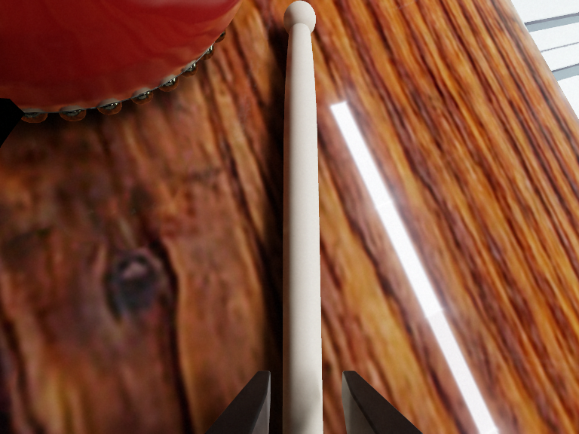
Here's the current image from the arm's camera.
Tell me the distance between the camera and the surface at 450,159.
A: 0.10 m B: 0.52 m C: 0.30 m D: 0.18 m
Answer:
D
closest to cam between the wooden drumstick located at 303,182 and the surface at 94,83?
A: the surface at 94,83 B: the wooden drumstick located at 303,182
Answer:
A
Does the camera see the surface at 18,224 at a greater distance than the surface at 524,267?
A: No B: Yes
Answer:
A
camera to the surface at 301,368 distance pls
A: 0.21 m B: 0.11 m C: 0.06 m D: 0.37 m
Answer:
B
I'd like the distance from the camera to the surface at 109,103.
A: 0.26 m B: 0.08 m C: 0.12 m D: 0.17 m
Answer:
C
